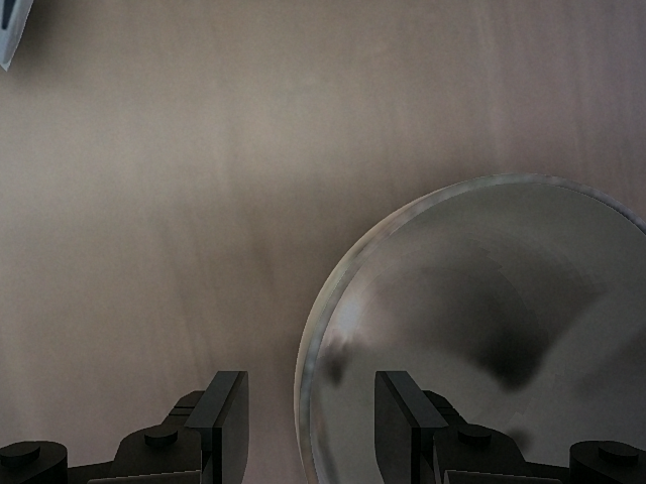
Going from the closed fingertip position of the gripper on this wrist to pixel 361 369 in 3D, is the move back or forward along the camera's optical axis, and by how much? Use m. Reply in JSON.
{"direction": "forward", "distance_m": 0.062}

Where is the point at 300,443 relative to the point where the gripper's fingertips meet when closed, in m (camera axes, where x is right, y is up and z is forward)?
(-0.003, -0.006, 0.004)

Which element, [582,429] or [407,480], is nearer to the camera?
[407,480]

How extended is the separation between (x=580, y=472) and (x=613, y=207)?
87 millimetres

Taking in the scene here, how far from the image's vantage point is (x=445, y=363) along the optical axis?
0.187m

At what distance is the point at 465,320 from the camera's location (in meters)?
0.188

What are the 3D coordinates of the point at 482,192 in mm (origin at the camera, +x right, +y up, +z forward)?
(44, 14, 143)

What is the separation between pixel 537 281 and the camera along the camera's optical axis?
0.179 metres

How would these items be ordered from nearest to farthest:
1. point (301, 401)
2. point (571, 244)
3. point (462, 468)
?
point (462, 468) < point (301, 401) < point (571, 244)

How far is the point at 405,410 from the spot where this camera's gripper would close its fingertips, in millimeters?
30

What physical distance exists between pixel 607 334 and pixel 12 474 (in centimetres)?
17.0

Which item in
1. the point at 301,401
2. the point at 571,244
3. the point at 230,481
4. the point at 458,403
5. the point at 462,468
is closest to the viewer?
the point at 462,468

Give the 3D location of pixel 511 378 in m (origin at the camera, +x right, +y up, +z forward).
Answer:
(0.068, -0.050, 0.189)

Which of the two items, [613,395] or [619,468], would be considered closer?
[619,468]

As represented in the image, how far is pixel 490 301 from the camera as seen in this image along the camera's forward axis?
0.618ft

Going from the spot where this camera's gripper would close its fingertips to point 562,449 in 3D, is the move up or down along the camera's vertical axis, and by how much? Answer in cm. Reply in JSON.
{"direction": "down", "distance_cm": 2.8}

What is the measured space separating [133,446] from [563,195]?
12.1 cm

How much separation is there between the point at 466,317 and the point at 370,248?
82mm

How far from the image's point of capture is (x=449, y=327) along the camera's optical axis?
187mm

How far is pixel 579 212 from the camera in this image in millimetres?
148

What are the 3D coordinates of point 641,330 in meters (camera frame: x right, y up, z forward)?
(0.098, -0.027, 0.161)

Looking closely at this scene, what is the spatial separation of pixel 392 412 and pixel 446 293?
0.090 meters

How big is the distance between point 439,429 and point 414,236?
8.8 centimetres

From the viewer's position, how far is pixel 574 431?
0.571ft

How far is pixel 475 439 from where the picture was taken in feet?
0.251

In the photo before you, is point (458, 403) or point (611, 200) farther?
point (458, 403)

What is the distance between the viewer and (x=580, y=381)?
177 mm
